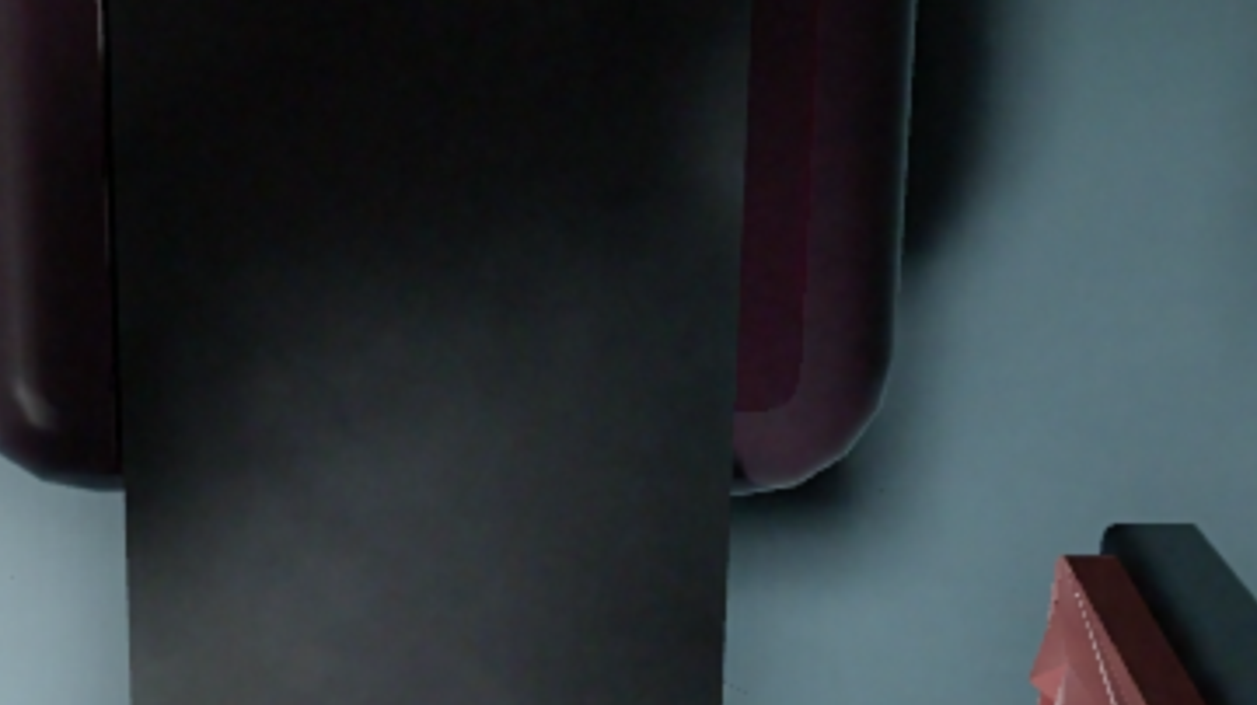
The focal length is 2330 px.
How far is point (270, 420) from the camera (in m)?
0.109
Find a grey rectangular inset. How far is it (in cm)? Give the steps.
Pixel: (466, 291)
Edge pixels: (122, 378), (735, 378)
Apparent size = 735 - 122 = 613 px
Physical size ≈ 2.9 cm
Depth = focal length × physical size / apparent size = 2330 × 2.9 / 613 = 11.0 cm
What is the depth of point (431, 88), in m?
0.105
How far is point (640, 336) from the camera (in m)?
0.108
